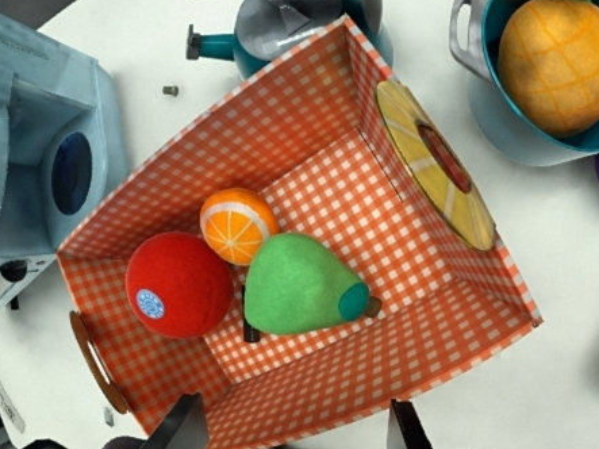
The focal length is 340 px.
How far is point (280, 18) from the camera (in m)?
0.189
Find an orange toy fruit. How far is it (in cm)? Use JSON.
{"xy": [235, 234], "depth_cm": 21.4}
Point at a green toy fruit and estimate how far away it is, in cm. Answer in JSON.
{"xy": [285, 287], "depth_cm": 18.3}
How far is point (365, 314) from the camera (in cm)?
22.1
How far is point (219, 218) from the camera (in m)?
0.212
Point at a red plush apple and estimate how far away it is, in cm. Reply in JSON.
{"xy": [169, 286], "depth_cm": 19.3}
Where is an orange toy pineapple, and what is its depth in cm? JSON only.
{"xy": [553, 80], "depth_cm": 14.7}
